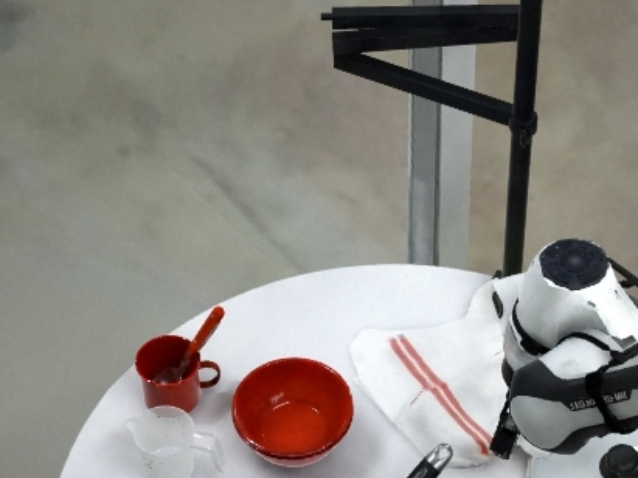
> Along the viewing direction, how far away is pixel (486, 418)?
Approximately 2.9 m
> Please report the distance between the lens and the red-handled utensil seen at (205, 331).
Approximately 2.9 m
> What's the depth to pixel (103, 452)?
Approximately 2.9 m
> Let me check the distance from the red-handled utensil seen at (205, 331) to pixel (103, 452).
Approximately 0.2 m
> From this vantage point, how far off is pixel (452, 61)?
Approximately 3.2 m
